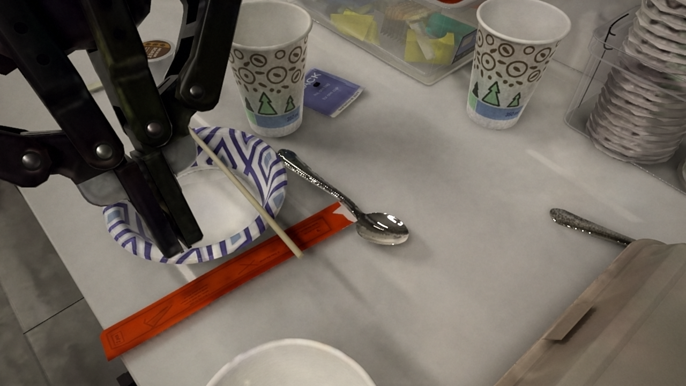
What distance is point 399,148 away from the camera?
48.0cm

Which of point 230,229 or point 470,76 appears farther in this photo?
point 470,76

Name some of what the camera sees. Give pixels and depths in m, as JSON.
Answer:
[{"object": "paper cup", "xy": [263, 47], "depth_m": 0.393}, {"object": "metal utensil", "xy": [585, 227], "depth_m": 0.409}, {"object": "chopstick", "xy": [222, 165], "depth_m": 0.399}, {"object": "metal spoon", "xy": [385, 229], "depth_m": 0.404}, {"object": "clear plastic container", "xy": [670, 133], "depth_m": 0.424}, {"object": "orange strip packet", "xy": [161, 315], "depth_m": 0.344}]

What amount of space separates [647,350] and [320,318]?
21.2cm

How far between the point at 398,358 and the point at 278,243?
13.6 centimetres

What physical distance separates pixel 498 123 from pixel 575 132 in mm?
88

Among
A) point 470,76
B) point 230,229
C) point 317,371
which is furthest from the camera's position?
point 470,76

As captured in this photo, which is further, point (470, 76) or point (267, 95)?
point (470, 76)

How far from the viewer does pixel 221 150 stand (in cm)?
43.6

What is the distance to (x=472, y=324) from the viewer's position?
0.35 metres

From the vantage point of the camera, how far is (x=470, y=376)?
32.3cm

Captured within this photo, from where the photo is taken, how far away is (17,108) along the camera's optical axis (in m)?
0.52

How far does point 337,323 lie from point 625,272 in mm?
210

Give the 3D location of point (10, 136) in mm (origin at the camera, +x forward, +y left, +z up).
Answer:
(128, 93, 16)

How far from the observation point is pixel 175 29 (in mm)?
636

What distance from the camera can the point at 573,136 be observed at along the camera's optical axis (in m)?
0.50

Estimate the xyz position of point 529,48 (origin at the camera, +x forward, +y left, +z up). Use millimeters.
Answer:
(416, -170, 132)

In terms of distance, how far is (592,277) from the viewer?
0.38 metres
